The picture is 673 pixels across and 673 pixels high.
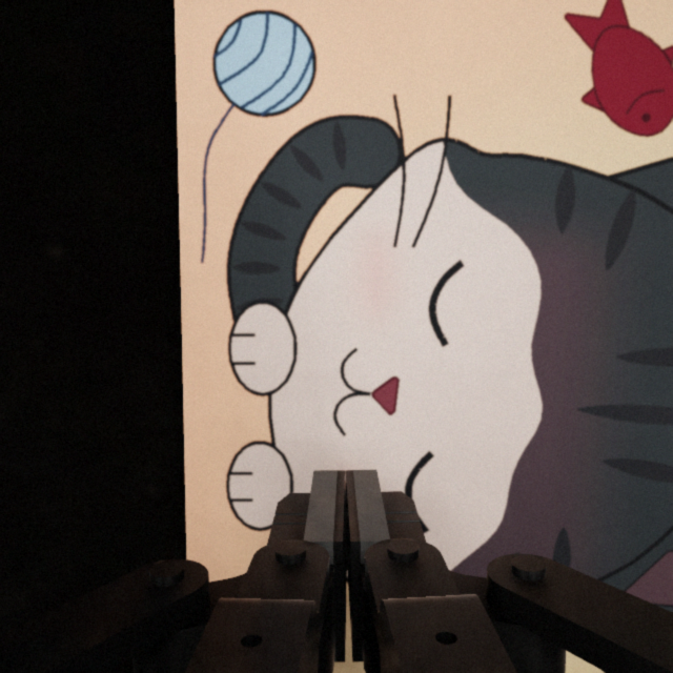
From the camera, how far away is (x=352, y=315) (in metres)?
0.200

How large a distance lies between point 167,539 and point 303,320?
0.077 meters

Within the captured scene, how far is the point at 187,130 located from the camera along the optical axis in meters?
0.192

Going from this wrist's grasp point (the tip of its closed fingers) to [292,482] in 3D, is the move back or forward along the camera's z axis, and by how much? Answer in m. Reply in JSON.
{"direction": "forward", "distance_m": 0.056}

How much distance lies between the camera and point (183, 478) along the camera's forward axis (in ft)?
0.689

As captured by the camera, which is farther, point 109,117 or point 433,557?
point 109,117

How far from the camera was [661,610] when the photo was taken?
96 millimetres

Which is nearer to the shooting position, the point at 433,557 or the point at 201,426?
the point at 433,557

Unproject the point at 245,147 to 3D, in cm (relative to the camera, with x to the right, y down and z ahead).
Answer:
(-2.4, -5.0, 19.3)

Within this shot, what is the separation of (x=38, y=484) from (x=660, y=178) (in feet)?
0.638

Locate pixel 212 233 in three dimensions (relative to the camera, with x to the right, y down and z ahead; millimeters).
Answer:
(-34, -28, 196)

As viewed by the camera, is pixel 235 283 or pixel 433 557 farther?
pixel 235 283

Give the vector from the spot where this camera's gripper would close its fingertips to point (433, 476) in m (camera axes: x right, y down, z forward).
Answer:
(0.026, 0.001, 0.056)

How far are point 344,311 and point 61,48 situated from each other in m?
0.103

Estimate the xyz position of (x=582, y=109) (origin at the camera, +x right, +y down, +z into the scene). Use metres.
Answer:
(0.065, -0.060, 0.191)

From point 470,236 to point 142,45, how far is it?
0.101 m

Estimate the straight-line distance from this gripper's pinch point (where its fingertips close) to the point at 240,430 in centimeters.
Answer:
6.3

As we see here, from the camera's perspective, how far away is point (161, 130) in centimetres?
19.5

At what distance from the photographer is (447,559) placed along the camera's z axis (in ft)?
0.692

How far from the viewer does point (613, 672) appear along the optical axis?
3.53 inches

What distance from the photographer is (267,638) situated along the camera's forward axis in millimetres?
83

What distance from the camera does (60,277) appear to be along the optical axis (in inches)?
7.91

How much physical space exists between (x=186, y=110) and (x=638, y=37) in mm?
120

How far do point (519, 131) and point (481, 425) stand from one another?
0.081 meters

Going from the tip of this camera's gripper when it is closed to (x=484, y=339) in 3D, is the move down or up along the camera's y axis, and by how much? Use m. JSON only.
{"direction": "up", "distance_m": 0.039}
